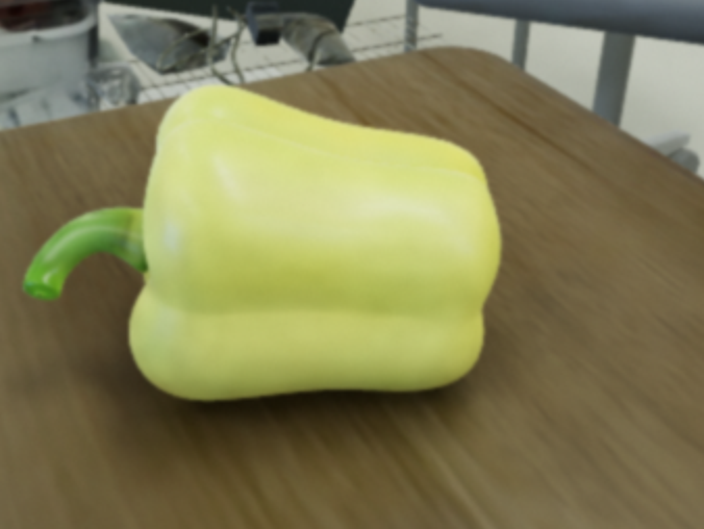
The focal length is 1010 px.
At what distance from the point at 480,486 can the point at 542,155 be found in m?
0.111

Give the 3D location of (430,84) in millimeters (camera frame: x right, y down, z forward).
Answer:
(21, -49, 275)

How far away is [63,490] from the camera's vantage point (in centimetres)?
15.0

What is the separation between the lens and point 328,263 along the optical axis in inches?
5.78

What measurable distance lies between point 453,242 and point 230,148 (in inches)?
1.41

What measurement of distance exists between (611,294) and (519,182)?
1.78 inches

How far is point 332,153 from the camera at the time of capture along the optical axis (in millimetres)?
158

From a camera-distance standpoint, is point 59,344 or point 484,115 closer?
point 59,344

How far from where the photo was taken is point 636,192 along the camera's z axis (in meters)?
0.228

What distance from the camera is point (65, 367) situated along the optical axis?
17.3 centimetres

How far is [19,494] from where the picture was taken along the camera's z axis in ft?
0.489

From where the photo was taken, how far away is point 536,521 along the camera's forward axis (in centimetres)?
14.7

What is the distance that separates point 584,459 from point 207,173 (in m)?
0.073

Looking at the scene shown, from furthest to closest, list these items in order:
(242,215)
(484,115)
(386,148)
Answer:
(484,115)
(386,148)
(242,215)

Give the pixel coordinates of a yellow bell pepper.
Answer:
(407, 225)

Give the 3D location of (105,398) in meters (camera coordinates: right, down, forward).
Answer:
(-0.041, 0.022, 0.167)

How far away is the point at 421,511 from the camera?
14.8cm
